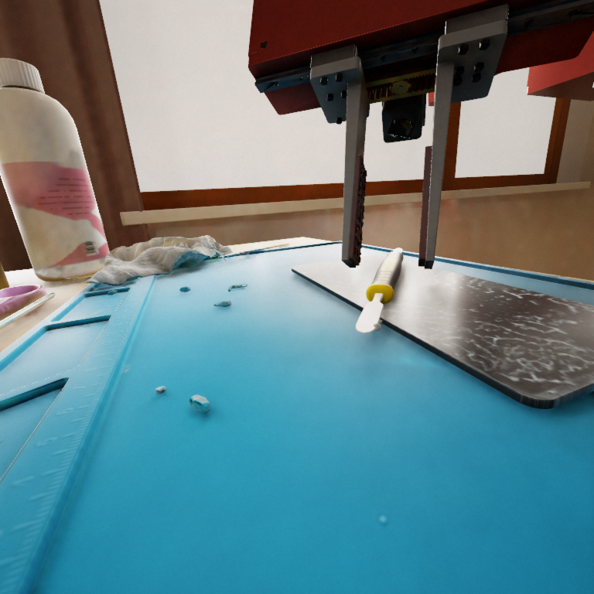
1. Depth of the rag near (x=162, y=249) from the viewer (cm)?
24.0 cm
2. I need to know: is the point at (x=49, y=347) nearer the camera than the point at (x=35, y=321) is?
yes
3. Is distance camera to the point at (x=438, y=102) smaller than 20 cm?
yes
